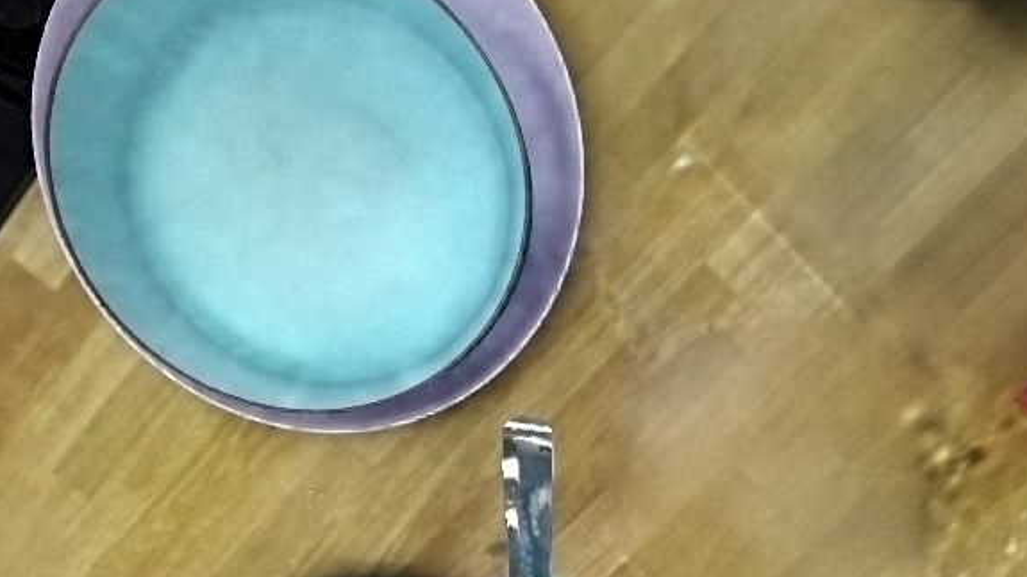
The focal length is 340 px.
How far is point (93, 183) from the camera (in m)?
0.138
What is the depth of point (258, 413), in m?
0.169
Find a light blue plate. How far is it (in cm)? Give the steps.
Pixel: (267, 136)
Edges: (125, 331), (448, 8)
Size in the image = sqrt((448 - 125)**2 + (331 - 8)**2) = 457 px
True size ~ 18.7 cm
Depth = focal length * true size / size in the image = 340 * 18.7 / 457 = 13.9 cm
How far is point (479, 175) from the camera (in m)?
0.155
